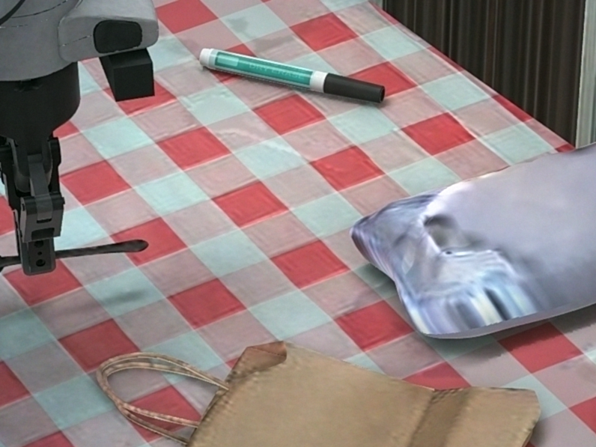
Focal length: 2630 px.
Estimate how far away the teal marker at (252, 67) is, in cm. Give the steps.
Actual size ≈ 10.0 cm
Opposite edges: (200, 56), (323, 82)
Size in the image = √((323 - 200)² + (82 - 56)²) = 126 px
Depth = focal length × actual size / size in the image = 2630 × 10.0 / 126 = 208.7 cm
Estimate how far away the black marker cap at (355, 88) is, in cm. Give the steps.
Actual size ≈ 4.7 cm
Opposite edges: (323, 82), (384, 94)
Size in the image = √((384 - 323)² + (94 - 82)²) = 62 px
Depth = focal length × actual size / size in the image = 2630 × 4.7 / 62 = 199.4 cm
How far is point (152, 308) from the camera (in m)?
1.778
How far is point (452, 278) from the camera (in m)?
1.736
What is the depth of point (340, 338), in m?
1.759
